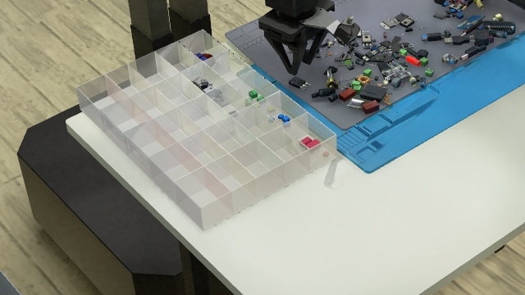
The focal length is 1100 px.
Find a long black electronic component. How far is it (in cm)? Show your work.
Location: (508, 24)
Endpoints: (482, 27), (515, 28)
Span in the image = √((515 − 482)² + (28 − 27)²) = 33 px
Real span ≈ 5.1 cm
Depth = focal length × real span / span in the image = 1100 × 5.1 / 33 = 170.0 cm
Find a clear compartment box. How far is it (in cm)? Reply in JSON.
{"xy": [203, 166], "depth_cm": 148.8}
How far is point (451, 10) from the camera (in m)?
1.80
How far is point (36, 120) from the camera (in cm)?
296.7
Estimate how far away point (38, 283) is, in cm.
252.0
